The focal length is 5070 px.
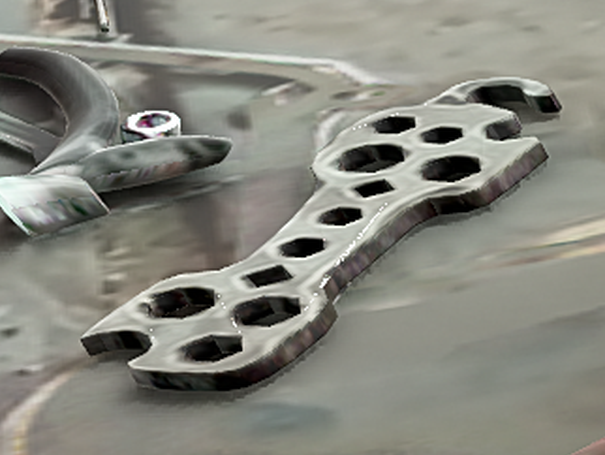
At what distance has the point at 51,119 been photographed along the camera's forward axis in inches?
47.83

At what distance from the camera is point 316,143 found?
3.856 ft

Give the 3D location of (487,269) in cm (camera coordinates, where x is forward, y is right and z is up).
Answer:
(109.2, 4.0, -0.9)

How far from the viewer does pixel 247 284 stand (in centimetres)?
108.9

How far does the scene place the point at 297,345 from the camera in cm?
106.0

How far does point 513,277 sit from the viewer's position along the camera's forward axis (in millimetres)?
1086

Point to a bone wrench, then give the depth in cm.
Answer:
(280, 269), 109.7 cm

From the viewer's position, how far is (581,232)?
3.622ft

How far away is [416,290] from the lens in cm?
108.7

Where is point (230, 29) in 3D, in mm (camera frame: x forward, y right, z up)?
(1256, -18, 49)

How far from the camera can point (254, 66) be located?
1.23 m

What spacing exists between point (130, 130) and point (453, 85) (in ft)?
0.26
